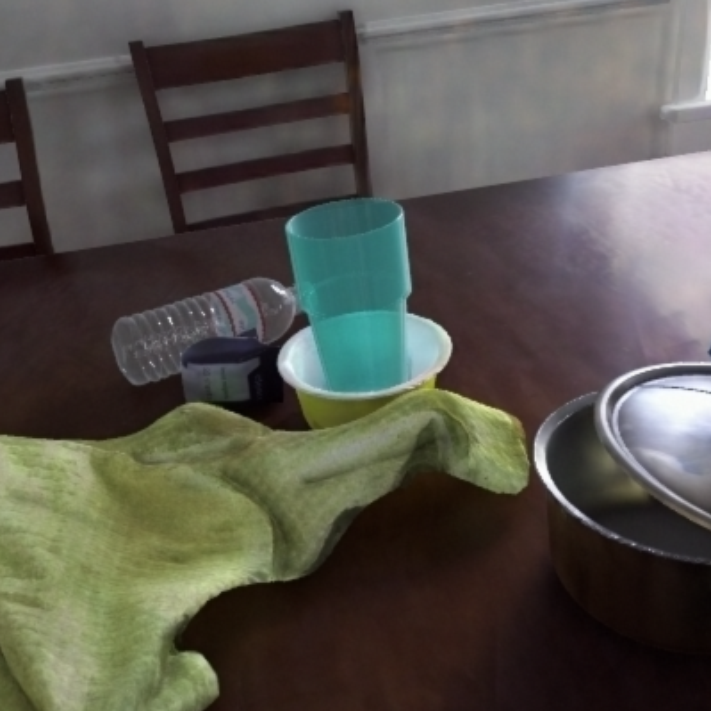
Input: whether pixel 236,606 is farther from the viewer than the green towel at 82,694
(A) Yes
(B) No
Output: A
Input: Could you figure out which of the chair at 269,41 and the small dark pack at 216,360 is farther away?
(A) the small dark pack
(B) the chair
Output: B
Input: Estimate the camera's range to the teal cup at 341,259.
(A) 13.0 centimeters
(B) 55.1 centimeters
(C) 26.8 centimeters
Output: B
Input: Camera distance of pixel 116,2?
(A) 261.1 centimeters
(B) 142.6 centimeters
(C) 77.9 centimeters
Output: B
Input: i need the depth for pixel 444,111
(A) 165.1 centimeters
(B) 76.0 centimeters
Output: A
